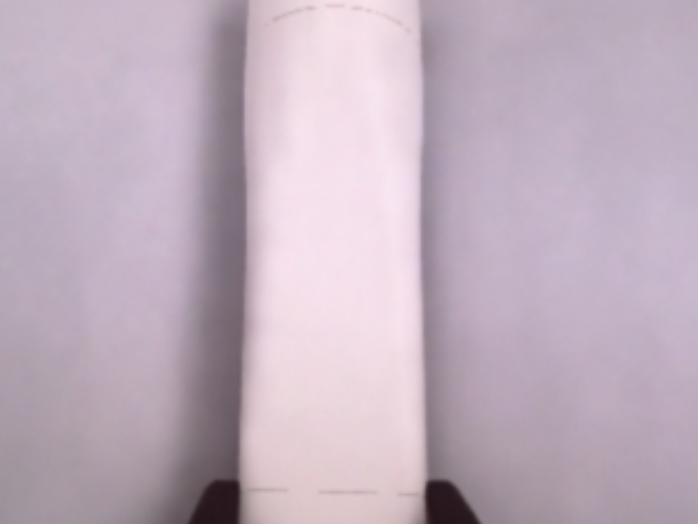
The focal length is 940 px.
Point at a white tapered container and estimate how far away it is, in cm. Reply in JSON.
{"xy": [367, 471], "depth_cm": 9.0}
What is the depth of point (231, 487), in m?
0.090
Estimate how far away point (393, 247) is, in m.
0.100
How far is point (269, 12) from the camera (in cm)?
11.7
